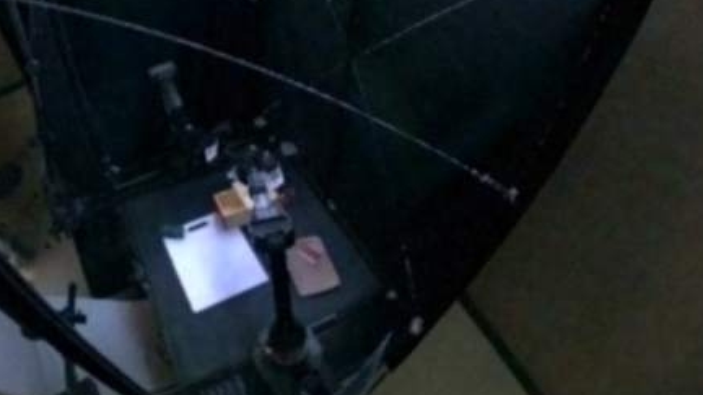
<question>Edge to edge, how wide is the white cutting board located at (204,267)? I need it in meters.</question>
<answer>0.28 m.</answer>
<question>i need the depth for the white cutting board located at (204,267)
I need it in meters.</question>
<answer>1.29 m.</answer>
